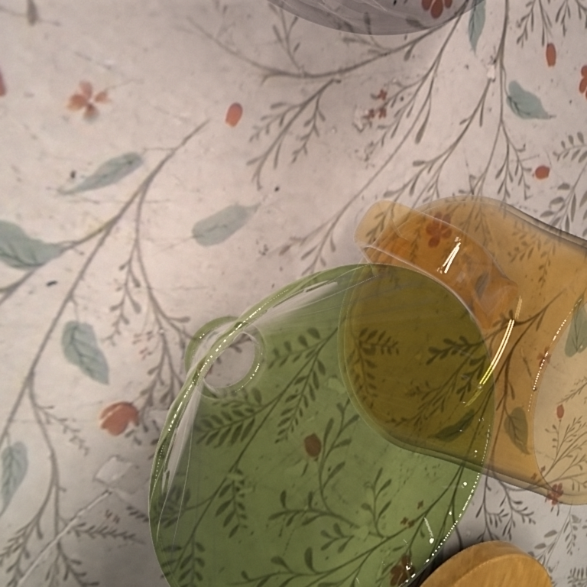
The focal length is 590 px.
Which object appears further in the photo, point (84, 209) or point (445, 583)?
point (445, 583)

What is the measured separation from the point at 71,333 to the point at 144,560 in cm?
9.0

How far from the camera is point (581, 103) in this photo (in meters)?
0.268

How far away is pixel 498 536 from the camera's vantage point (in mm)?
312

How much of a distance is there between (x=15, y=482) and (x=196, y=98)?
133mm

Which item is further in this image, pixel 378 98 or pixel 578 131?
pixel 578 131

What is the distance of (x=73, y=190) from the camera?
0.570ft

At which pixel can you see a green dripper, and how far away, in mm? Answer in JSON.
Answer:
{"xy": [369, 471], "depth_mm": 179}

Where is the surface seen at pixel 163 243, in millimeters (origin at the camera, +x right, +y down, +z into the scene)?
(-42, -16, 190)

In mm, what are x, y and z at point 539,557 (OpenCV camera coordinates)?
(140, 150, 335)

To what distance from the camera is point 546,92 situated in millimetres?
256

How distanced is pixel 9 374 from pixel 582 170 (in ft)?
0.841

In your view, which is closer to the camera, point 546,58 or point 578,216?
point 546,58

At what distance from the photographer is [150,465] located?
206 mm

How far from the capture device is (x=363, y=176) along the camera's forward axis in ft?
0.724

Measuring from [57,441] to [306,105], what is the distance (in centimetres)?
13.8

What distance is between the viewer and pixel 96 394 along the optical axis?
0.626ft

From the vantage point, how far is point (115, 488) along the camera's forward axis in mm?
201
